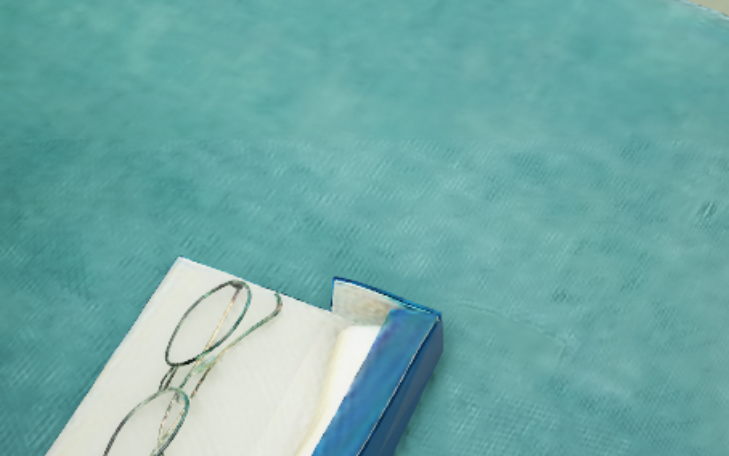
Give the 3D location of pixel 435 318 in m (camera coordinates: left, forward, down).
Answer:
(-0.035, 0.705, 0.045)

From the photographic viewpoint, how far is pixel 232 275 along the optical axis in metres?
0.75

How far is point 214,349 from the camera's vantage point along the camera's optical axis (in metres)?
0.72

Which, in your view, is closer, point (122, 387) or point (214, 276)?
point (122, 387)

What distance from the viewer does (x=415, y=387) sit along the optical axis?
2.287 feet

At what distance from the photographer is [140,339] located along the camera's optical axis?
72.2 centimetres

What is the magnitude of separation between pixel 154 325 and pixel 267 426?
0.274ft

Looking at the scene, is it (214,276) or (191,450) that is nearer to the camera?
(191,450)

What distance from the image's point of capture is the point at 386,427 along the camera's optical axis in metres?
0.67

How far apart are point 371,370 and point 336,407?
0.088 ft

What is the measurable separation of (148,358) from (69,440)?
59 millimetres

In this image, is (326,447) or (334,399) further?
(334,399)

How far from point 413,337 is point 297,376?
0.06m

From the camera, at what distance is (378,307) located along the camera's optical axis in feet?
2.35

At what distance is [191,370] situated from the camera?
70.6 cm

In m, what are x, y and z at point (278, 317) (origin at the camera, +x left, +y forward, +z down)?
(0.044, 0.735, 0.046)

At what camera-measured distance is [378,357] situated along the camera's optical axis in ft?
2.25
